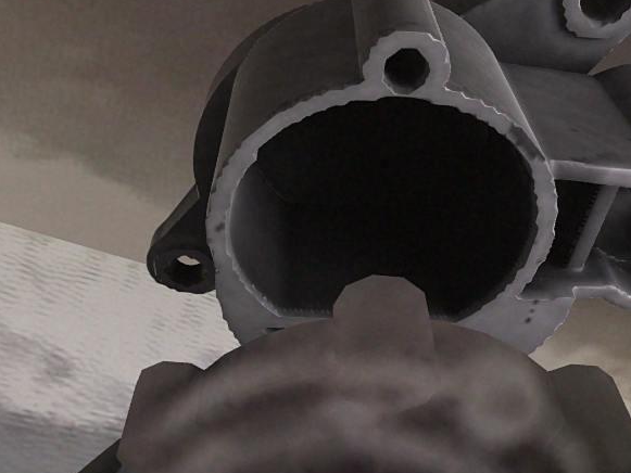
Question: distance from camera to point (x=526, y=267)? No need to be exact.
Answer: 15 centimetres

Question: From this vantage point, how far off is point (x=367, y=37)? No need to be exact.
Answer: 12 centimetres

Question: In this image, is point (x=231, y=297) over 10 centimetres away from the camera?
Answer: yes

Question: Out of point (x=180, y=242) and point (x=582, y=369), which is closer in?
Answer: point (x=582, y=369)

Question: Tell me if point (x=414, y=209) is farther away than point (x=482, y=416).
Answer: yes

